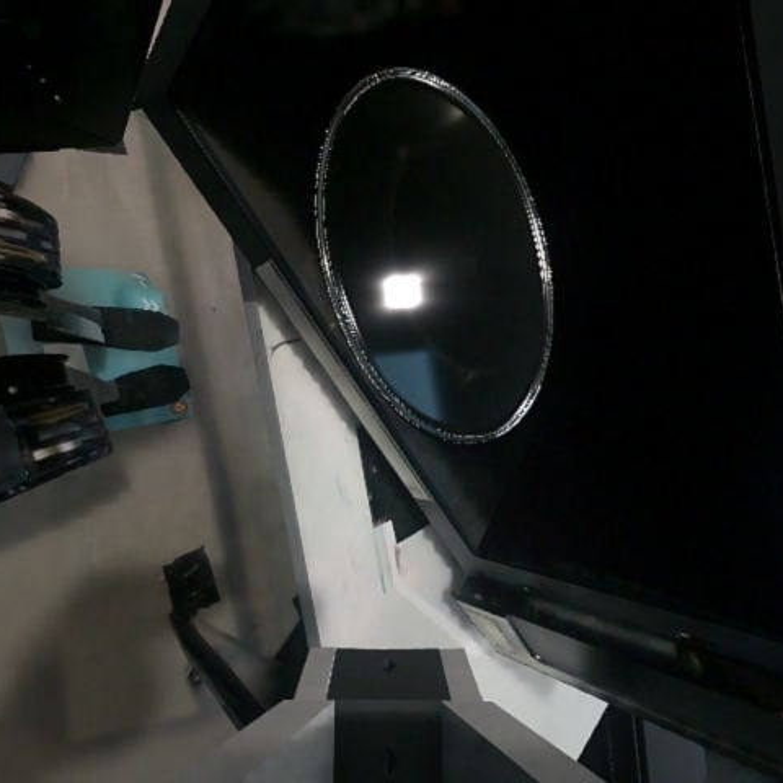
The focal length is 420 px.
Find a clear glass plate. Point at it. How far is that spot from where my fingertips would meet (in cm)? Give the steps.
Where the fingertips would meet: pixel (386, 681), depth: about 8.1 cm
Clear glass plate: pixel (431, 336), depth: about 39.7 cm
Ahead = object depth - fingertip depth = 39.7 - 8.1 = 31.6 cm
Right of the fingertips: about 4.5 cm
Down from the fingertips: about -10.8 cm
Total distance = sqrt(ahead^2 + right^2 + down^2) = sqrt(31.6^2 + 4.5^2 + (-10.8)^2) = 33.7 cm
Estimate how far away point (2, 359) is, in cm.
39.3
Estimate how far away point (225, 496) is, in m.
1.064
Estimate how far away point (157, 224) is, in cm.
99.0
